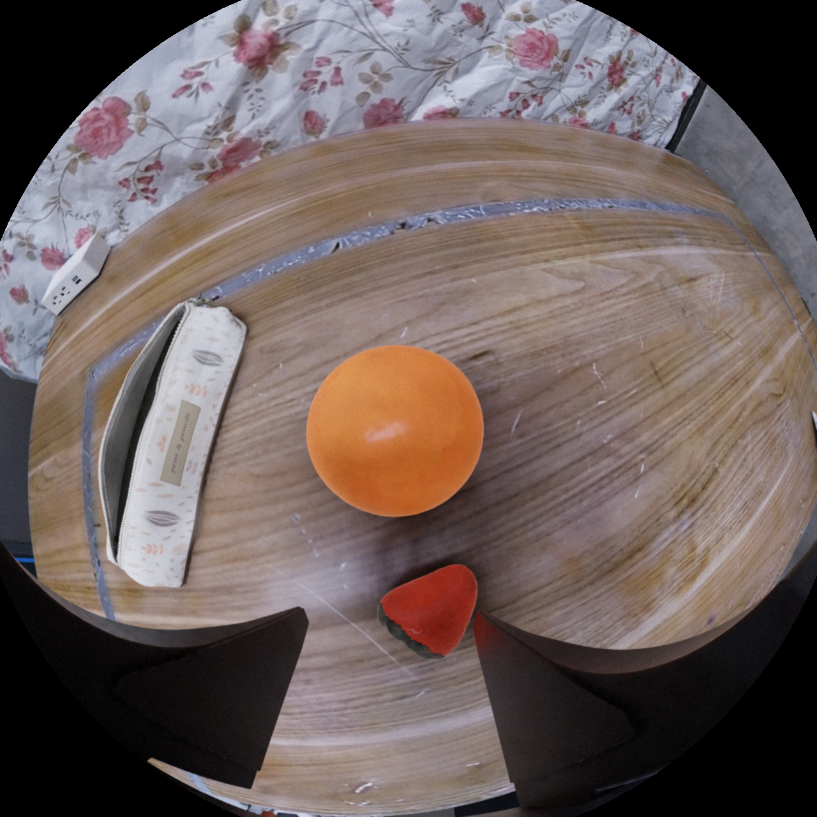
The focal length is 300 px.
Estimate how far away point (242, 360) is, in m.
0.190
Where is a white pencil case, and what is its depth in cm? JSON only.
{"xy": [173, 401], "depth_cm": 14.5}
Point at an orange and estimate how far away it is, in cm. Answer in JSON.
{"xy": [373, 433], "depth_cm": 9.6}
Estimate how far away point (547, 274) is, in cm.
20.3
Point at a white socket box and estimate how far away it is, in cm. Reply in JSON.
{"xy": [101, 256], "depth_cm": 25.1}
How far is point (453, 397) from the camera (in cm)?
10.6
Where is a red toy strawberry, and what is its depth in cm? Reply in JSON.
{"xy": [407, 609], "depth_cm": 11.0}
